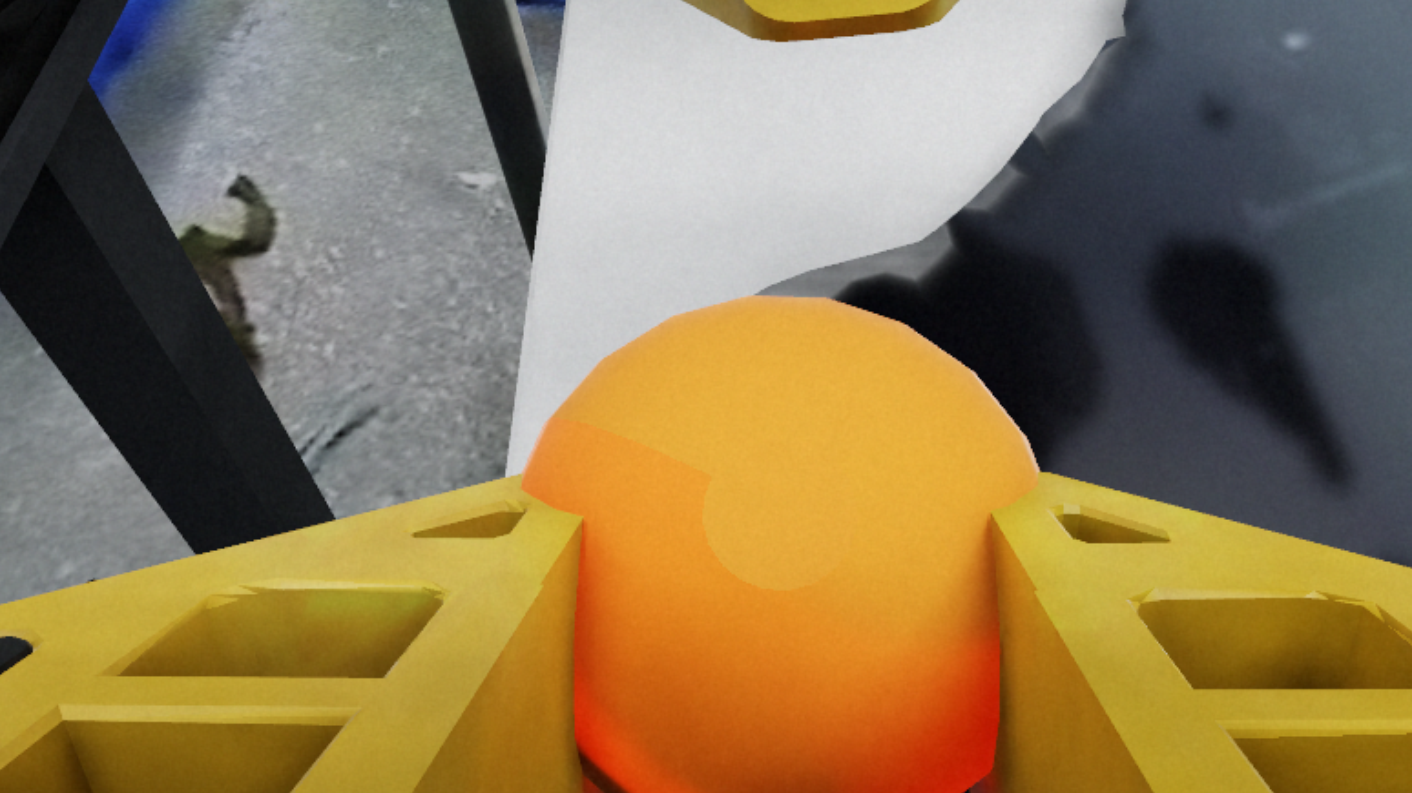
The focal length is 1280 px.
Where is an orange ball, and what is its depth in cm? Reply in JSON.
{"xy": [770, 571], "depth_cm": 6.6}
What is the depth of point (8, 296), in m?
0.445
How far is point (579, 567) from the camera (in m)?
0.069
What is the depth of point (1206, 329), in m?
0.270
